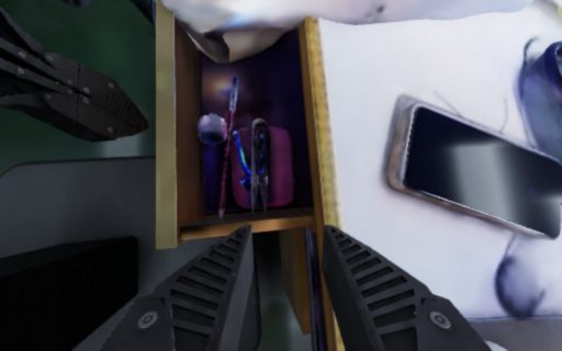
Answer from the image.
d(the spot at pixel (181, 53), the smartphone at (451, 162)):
11.1 in
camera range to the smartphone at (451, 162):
6.1 in
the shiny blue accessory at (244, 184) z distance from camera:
9.0 in
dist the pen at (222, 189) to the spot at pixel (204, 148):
2.5 in
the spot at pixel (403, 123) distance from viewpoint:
6.3 in
